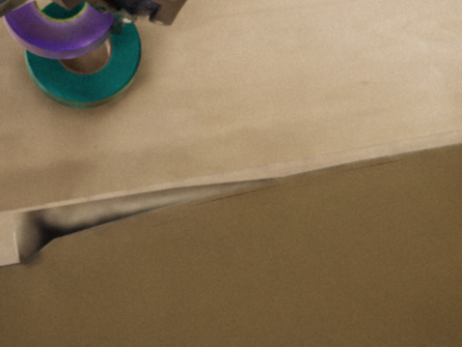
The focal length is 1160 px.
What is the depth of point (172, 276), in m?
0.261
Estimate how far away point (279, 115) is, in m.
0.783
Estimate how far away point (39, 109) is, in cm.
75.4
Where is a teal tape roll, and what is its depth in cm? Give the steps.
Location: (129, 51)
Edges: (35, 85), (140, 57)
Apparent span = sqrt((140 - 35)^2 + (85 - 57)^2) = 109 px
Real span ≈ 6.9 cm
Distance = focal length * real span / apparent span = 1160 * 6.9 / 109 = 73.4 cm
